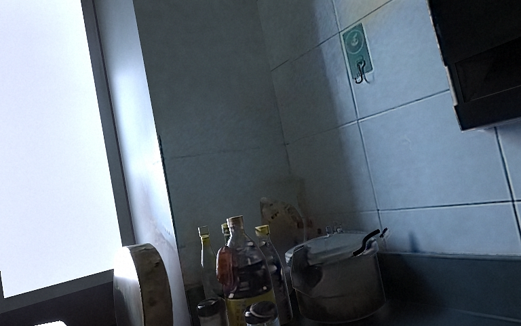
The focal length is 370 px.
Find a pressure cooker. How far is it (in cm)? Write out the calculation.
Pixel: (336, 285)
Edge pixels: (330, 226), (339, 323)
Size in the image = √((339 − 330)² + (323 − 226)²) = 97 px
Real size ≈ 24.1 cm
Depth = focal length × real size / size in the image = 370 × 24.1 / 97 = 91.9 cm
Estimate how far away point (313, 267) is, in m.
0.84
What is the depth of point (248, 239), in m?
0.87
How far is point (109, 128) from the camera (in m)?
1.37
